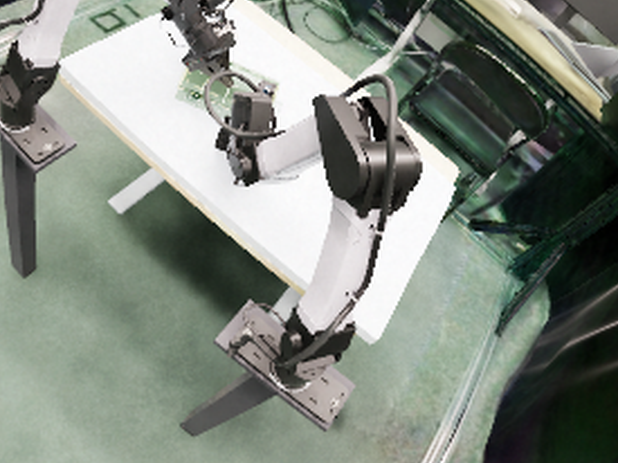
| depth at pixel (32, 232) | 1.11 m |
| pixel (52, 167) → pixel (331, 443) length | 1.18 m |
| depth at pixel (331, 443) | 1.43 m |
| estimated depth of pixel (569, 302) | 1.96 m |
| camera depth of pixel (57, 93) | 1.59 m |
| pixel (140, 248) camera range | 1.47 m |
